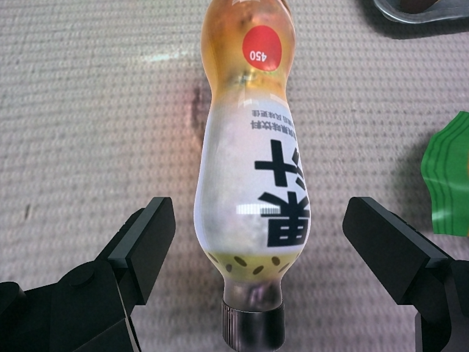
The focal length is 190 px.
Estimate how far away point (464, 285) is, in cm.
4.5
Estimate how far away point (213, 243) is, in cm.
8.3
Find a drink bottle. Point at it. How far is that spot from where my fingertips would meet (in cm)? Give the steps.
Where the fingertips would meet: pixel (258, 206), depth ~ 9.7 cm
Drink bottle: pixel (248, 55), depth ~ 10.4 cm
Forward = object depth - fingertip depth = 10.4 - 9.7 = 0.7 cm
Right of the fingertips ~ -0.5 cm
Down from the fingertips ~ -8.3 cm
Total distance = sqrt(forward**2 + right**2 + down**2) = sqrt(0.7**2 + (-0.5)**2 + (-8.3)**2) = 8.3 cm
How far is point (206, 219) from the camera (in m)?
0.085
